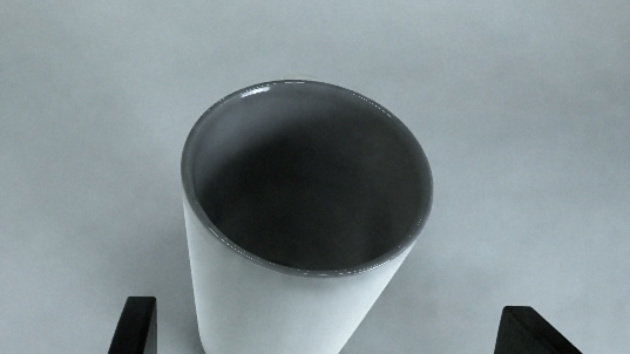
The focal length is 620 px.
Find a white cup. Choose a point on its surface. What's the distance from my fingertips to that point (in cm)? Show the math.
Where the fingertips would meet: pixel (319, 311), depth ≈ 17.0 cm
White cup: pixel (286, 172), depth ≈ 26.7 cm
Ahead = object depth - fingertip depth = 26.7 - 17.0 = 9.7 cm
Right of the fingertips ≈ 0.0 cm
Down from the fingertips ≈ -4.4 cm
Distance = √(ahead² + right² + down²) = √(9.7² + 0.0² + (-4.4)²) = 10.7 cm
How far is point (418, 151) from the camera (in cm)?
21.5
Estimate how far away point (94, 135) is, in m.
0.380
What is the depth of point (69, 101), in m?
0.395
